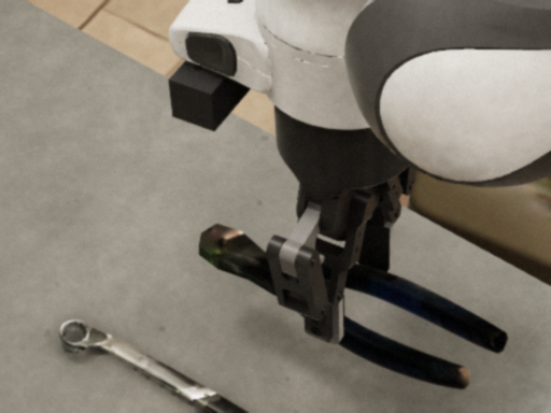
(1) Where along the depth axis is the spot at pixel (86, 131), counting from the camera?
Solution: ~108.0cm
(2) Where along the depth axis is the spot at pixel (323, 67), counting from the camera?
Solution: ~73.3cm
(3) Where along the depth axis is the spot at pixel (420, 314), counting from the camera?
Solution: ~91.2cm
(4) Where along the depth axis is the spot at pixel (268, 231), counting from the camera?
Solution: ~103.1cm
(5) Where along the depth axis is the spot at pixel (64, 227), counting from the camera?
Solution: ~102.4cm
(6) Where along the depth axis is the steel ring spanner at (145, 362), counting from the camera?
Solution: ~95.0cm
